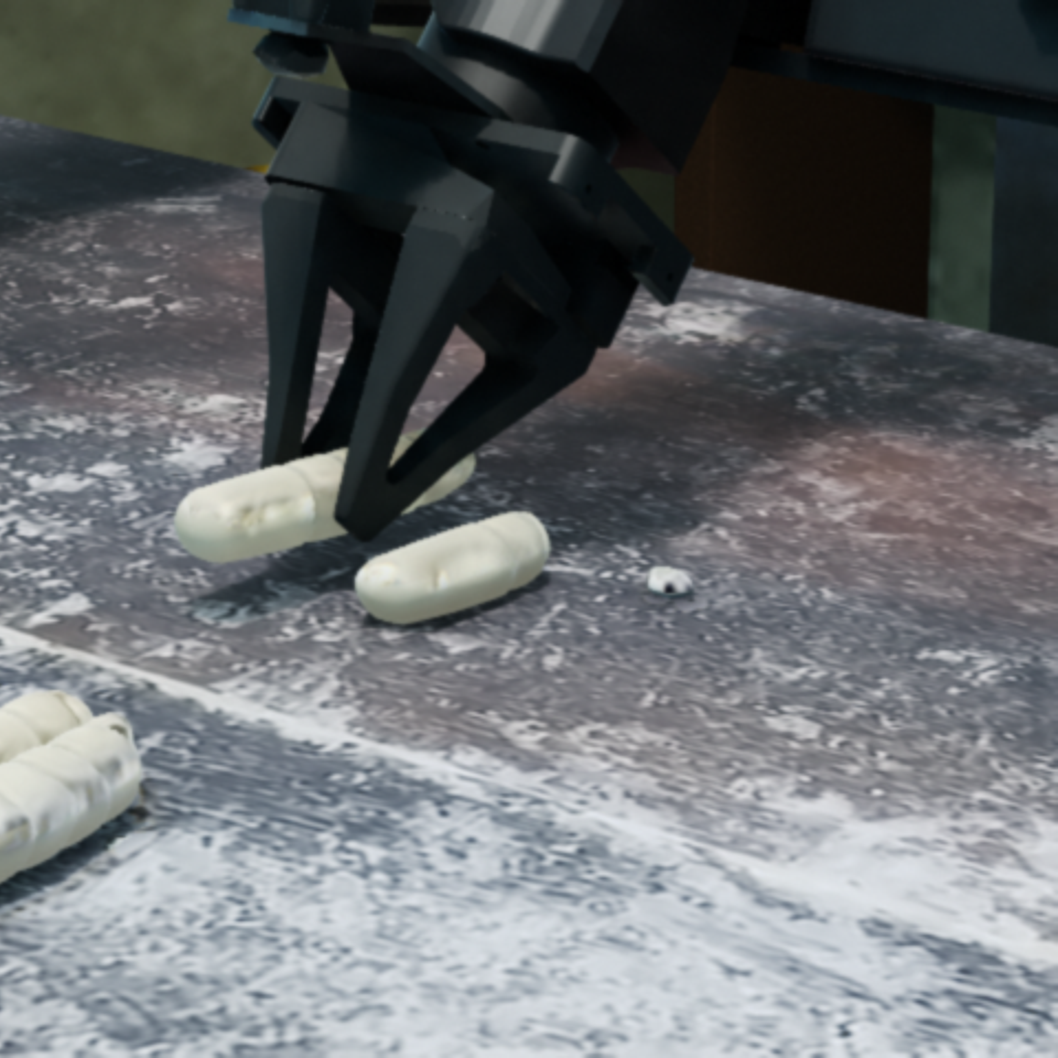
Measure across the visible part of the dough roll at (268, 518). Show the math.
Physical size ≈ 2.0 cm
Endpoints: (256, 471), (277, 550)
Apparent size = sqrt((277 - 256)^2 + (550 - 471)^2) = 82 px
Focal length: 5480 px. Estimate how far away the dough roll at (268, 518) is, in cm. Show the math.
Depth = focal length * physical size / apparent size = 5480 * 2.0 / 82 = 133.7 cm
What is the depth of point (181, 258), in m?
1.640
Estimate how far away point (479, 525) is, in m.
1.345
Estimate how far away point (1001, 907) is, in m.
1.157
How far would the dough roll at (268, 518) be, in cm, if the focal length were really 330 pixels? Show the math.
Depth = focal length * physical size / apparent size = 330 * 2.0 / 82 = 8.0 cm
